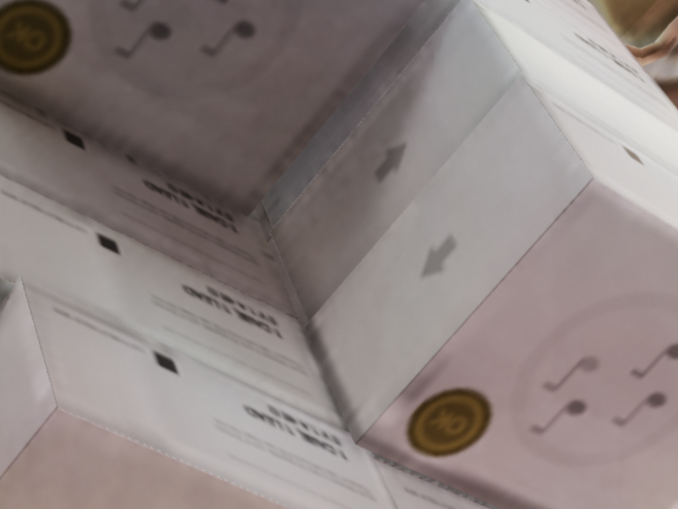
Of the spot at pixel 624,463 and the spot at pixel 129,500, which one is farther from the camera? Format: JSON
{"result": "spot at pixel 624,463"}
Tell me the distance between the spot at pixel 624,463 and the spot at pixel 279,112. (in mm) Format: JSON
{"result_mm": 131}
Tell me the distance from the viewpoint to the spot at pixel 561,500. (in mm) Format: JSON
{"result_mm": 479}
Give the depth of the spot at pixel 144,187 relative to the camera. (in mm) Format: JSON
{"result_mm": 486}
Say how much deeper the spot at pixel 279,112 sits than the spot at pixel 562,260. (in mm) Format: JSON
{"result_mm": 70}
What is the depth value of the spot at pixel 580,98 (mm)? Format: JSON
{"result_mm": 481}
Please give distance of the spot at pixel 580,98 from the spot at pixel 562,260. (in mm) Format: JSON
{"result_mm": 67}
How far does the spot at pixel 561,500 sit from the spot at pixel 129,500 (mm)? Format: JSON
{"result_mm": 141}
